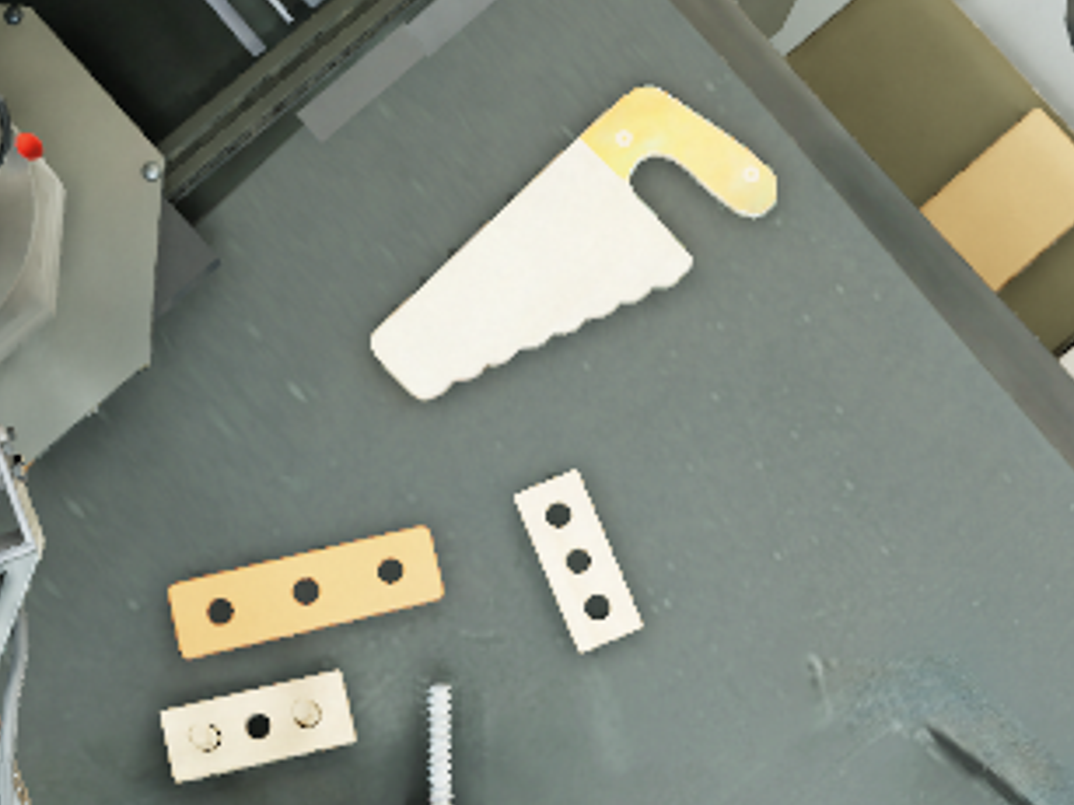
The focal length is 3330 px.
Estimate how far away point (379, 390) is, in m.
1.386
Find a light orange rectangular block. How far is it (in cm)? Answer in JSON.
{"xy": [988, 211], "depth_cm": 158.6}
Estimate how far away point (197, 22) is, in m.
1.412
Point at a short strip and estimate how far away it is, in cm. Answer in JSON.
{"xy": [571, 537], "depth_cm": 137.0}
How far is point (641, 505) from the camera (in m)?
1.379
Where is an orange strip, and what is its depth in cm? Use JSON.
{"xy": [274, 607], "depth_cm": 136.6}
